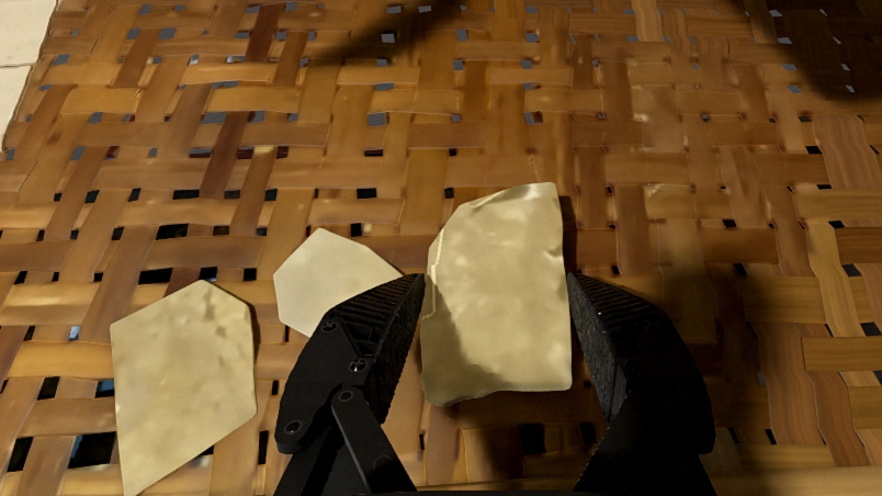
Query: Measure the gap from the fingertips to the woven bamboo tray at (x=649, y=161). Reply in plain English.
Result: Approximately 4.9 in.
